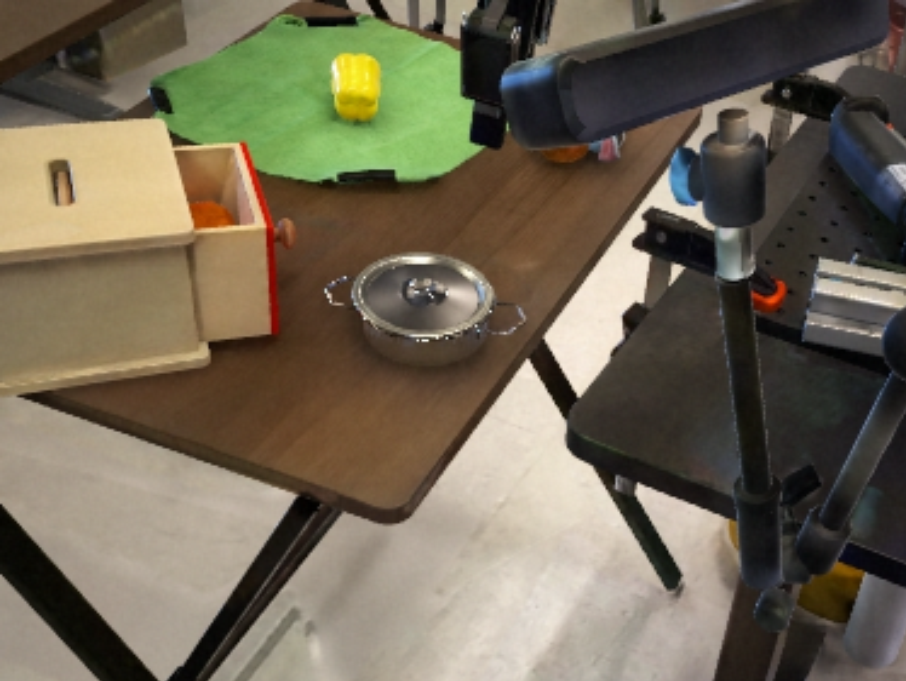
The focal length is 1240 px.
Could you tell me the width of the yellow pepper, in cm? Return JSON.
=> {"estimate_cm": 4.1}
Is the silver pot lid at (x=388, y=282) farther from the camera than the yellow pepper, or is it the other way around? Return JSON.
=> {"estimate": "yellow pepper"}
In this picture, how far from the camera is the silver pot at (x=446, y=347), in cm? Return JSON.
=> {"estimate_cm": 86.5}
